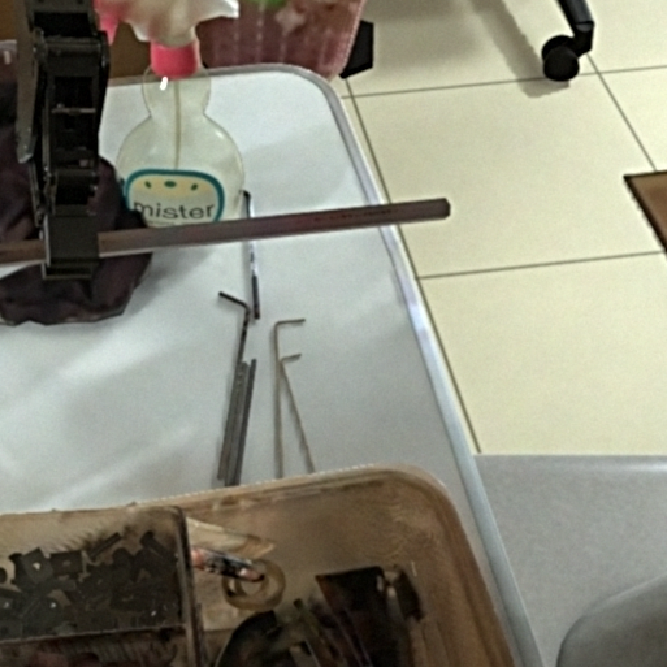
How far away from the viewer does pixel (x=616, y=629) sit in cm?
85.4
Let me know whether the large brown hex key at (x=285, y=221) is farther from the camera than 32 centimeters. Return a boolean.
true
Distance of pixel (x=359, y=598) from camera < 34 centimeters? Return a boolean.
false
